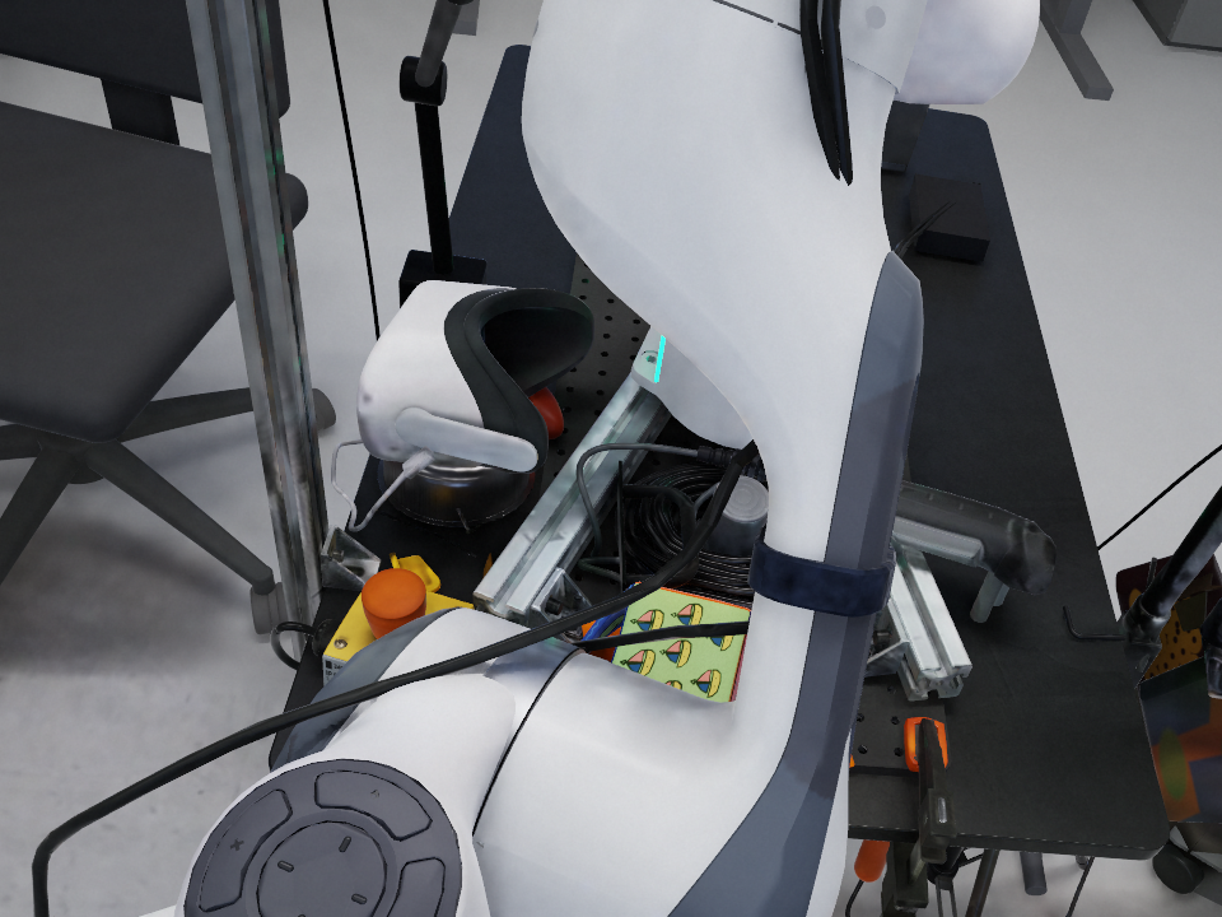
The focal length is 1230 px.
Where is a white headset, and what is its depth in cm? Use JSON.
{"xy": [416, 373], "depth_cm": 83.7}
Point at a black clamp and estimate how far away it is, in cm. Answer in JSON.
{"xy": [937, 829], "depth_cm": 76.7}
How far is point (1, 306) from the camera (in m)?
1.308
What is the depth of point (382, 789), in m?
0.332
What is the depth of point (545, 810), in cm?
38.0
